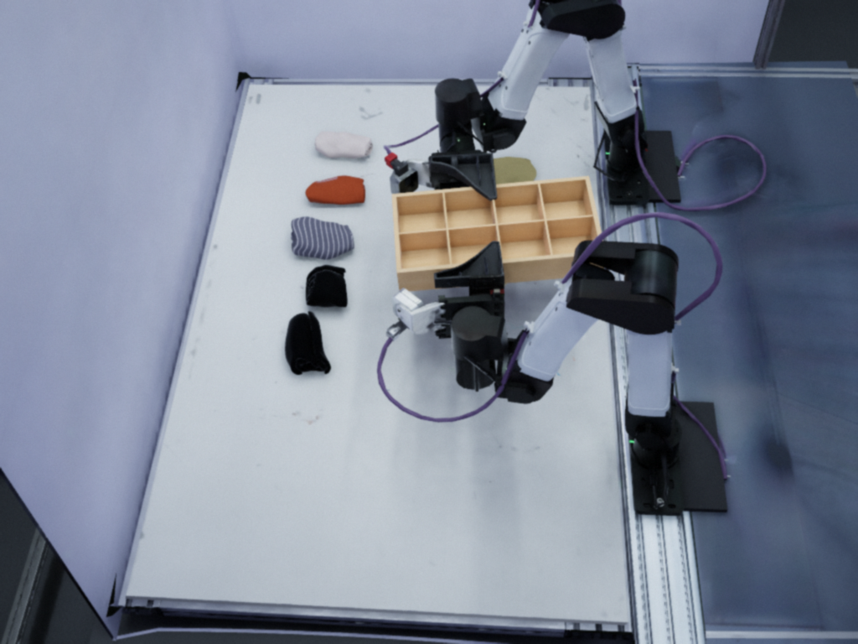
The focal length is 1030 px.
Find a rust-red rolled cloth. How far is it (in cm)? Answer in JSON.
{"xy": [346, 186], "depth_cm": 184.1}
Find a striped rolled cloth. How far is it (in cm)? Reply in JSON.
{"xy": [329, 241], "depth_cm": 175.4}
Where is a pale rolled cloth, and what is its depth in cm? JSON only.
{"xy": [327, 139], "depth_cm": 191.2}
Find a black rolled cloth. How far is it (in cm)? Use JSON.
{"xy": [307, 357], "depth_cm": 159.8}
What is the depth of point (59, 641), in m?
2.33
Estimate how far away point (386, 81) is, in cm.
207.4
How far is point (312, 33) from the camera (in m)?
2.02
